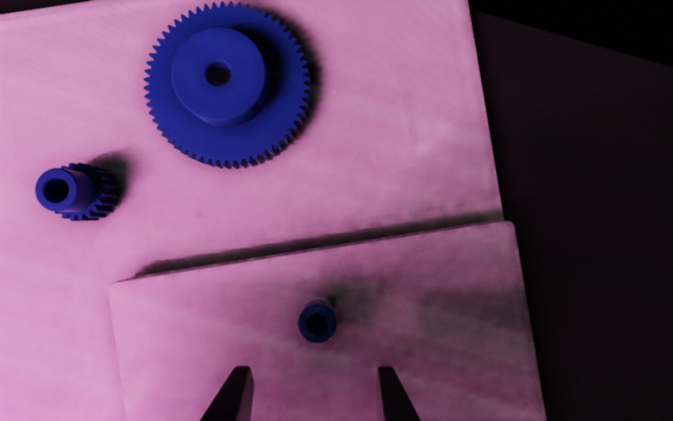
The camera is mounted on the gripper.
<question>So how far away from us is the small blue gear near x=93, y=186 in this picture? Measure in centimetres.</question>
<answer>14.4 cm.</answer>
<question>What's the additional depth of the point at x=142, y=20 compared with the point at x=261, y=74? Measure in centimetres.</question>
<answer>2.1 cm.</answer>
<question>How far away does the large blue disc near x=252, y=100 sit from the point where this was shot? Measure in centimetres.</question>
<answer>13.6 cm.</answer>
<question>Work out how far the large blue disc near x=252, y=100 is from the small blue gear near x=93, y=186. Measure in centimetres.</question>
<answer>6.8 cm.</answer>
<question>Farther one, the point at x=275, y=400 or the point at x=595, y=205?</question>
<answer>The point at x=595, y=205.</answer>
